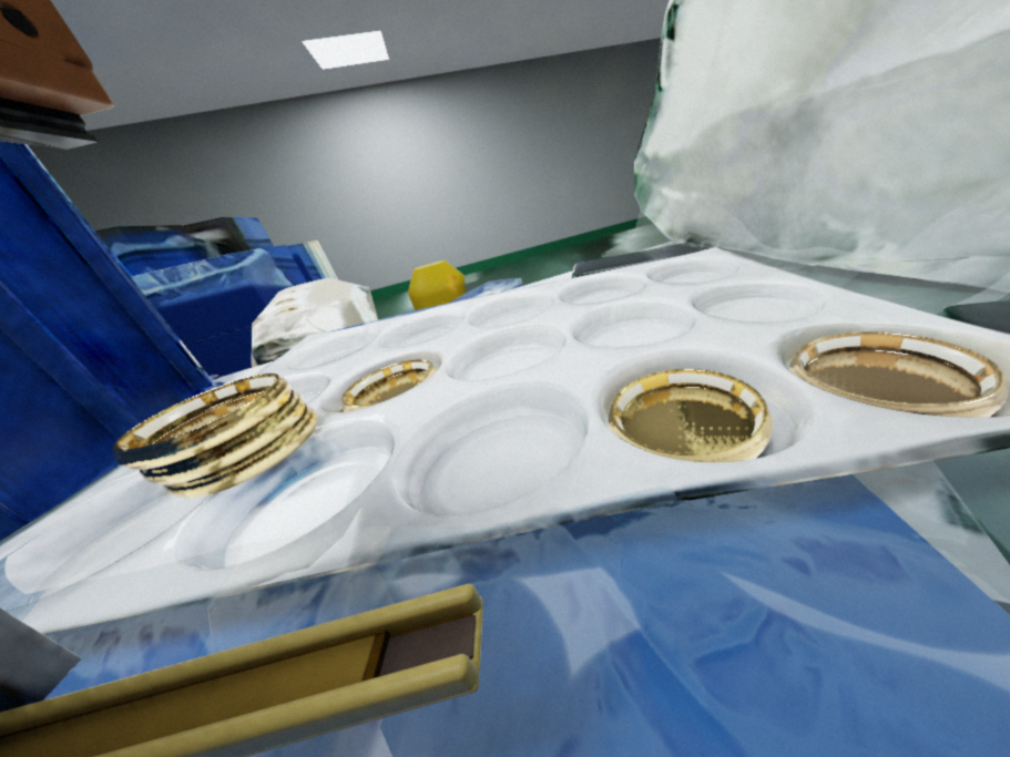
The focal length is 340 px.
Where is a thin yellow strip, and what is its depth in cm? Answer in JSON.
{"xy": [259, 683], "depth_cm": 4.2}
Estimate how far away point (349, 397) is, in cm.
24.3
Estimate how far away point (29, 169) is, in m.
0.238
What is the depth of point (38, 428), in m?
0.205
